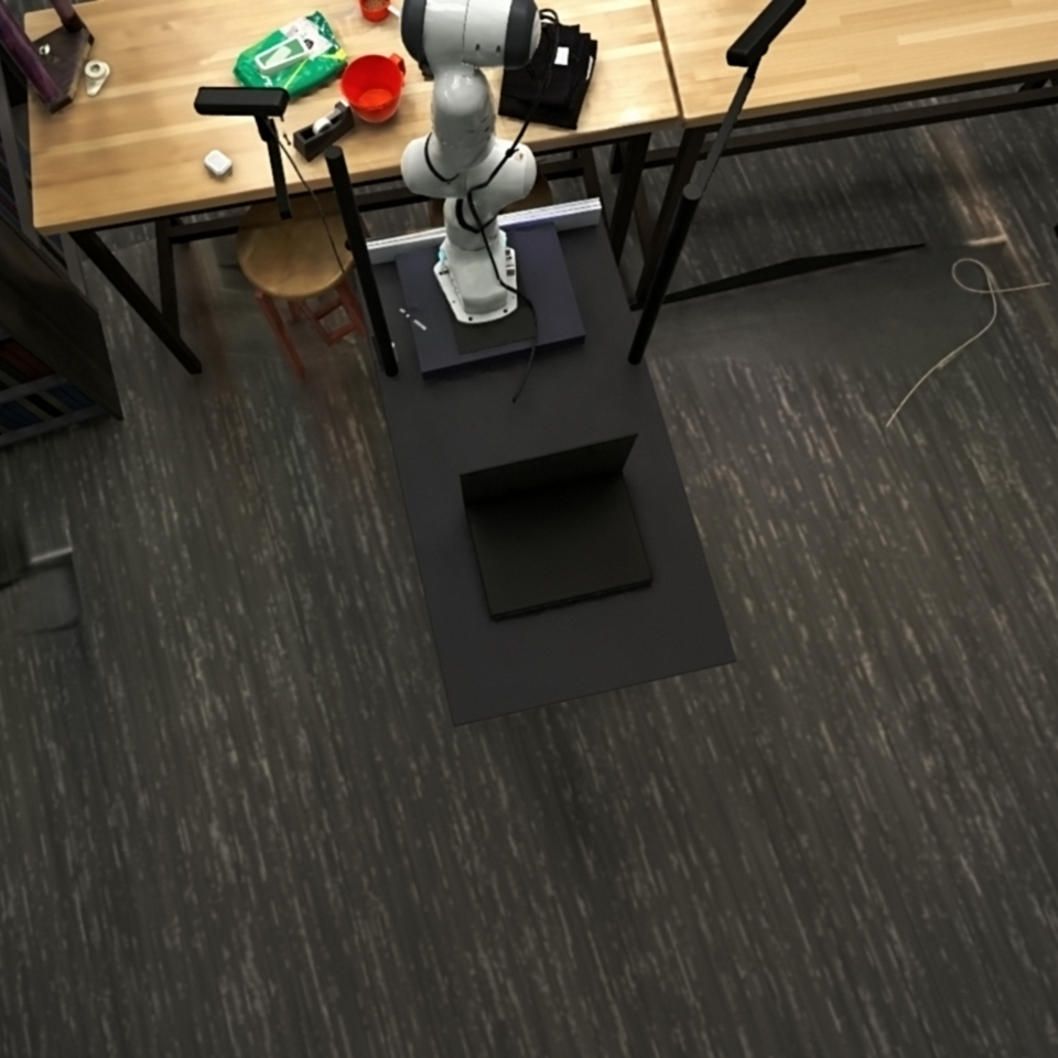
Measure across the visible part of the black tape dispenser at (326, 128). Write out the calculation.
Actual span ≈ 15.3 cm
Edges: (297, 150), (351, 110)
Apparent span = √((351 − 297)² + (150 − 110)²) = 67 px
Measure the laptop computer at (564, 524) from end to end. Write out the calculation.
Actual span ≈ 34.8 cm
Edges: (474, 545), (633, 509)
Apparent span = √((633 − 474)² + (545 − 509)²) = 163 px
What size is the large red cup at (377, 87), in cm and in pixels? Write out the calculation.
Actual span ≈ 14.2 cm
Edges: (340, 87), (402, 87)
Apparent span = 402 − 340 = 62 px
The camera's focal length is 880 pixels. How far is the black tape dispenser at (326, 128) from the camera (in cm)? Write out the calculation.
Depth = focal length × actual span / apparent span = 880 × 15.3 / 67 = 201.0 cm
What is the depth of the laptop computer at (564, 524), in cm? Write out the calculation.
Depth = focal length × actual span / apparent span = 880 × 34.8 / 163 = 187.9 cm
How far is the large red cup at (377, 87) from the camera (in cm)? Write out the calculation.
Depth = focal length × actual span / apparent span = 880 × 14.2 / 62 = 201.5 cm
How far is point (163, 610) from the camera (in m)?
2.839
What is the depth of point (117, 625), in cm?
283.8
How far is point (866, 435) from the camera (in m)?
2.815
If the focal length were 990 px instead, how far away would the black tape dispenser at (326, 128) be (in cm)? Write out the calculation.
Depth = focal length × actual span / apparent span = 990 × 15.3 / 67 = 226.1 cm
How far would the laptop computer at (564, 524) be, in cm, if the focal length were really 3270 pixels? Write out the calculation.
Depth = focal length × actual span / apparent span = 3270 × 34.8 / 163 = 698.1 cm
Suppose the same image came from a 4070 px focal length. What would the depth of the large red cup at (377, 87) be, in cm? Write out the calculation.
Depth = focal length × actual span / apparent span = 4070 × 14.2 / 62 = 932.2 cm
